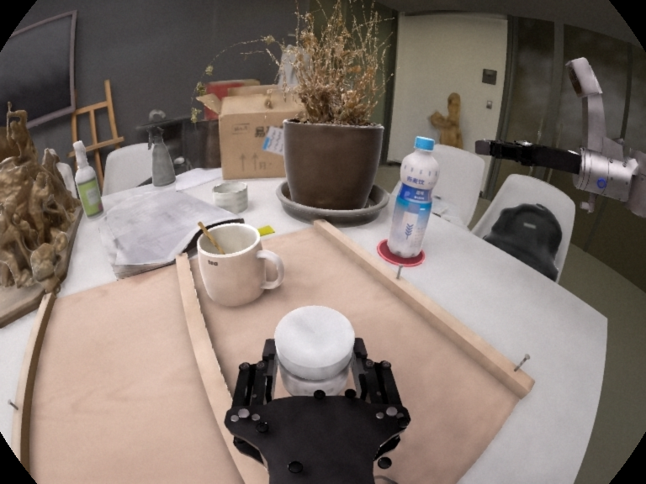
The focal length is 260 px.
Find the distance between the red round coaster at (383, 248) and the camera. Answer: 46.3 centimeters
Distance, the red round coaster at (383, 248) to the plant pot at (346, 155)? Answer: 19.0 centimeters
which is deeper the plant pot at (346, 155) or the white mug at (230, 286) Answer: the plant pot
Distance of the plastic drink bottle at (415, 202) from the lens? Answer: 38.0 centimeters
